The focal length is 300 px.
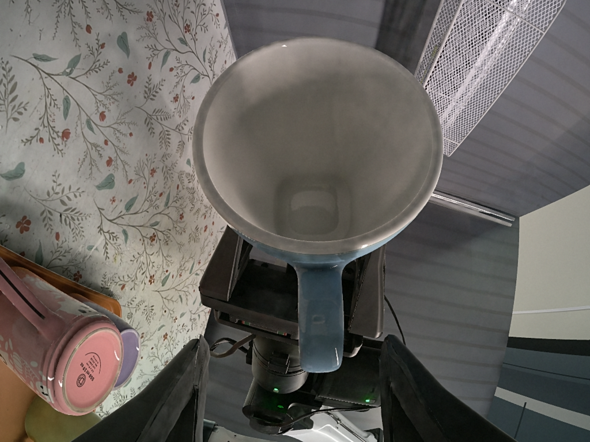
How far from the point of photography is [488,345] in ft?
2.442

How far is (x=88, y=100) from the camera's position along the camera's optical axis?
0.772ft

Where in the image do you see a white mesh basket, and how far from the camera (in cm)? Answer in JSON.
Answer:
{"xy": [435, 59], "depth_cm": 32.1}

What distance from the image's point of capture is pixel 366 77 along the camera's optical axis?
111 mm

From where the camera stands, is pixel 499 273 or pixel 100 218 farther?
pixel 499 273

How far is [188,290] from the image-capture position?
0.620 metres

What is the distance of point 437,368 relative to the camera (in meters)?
0.748

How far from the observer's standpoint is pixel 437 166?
0.274ft

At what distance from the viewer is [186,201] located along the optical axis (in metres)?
0.526

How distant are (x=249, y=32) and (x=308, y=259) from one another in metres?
0.575

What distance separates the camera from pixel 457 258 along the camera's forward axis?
0.841 metres

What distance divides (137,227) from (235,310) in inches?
11.24

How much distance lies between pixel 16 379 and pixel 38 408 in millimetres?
44

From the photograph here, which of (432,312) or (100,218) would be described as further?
(432,312)

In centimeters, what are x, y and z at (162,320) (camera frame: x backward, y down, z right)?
(-52.1, 19.3, -25.6)

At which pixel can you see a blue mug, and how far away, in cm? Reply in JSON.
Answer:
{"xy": [334, 121], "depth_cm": 14.6}

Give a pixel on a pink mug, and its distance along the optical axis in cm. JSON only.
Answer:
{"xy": [89, 355], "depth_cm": 16.6}

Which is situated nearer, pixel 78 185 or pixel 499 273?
pixel 78 185

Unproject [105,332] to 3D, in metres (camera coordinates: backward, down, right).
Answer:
(-0.180, 0.083, -0.140)

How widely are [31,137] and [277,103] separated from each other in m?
0.225
